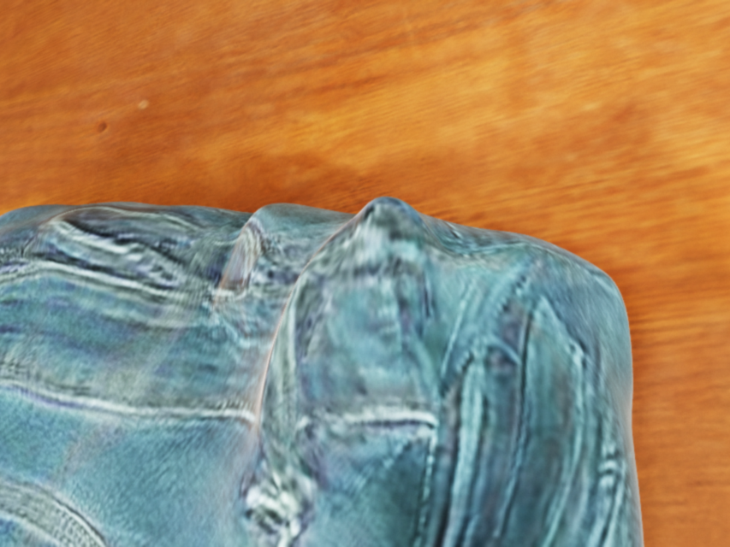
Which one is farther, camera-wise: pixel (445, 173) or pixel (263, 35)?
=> Pixel (263, 35)
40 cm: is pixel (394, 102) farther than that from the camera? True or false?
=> False
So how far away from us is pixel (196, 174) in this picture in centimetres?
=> Around 34.8 cm
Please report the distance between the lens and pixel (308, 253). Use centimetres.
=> Around 23.3 cm
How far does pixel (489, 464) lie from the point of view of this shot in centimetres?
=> Around 17.7 cm
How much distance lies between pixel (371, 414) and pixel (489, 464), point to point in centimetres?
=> Around 2.6 cm
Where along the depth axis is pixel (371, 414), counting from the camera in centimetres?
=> Around 18.7 cm
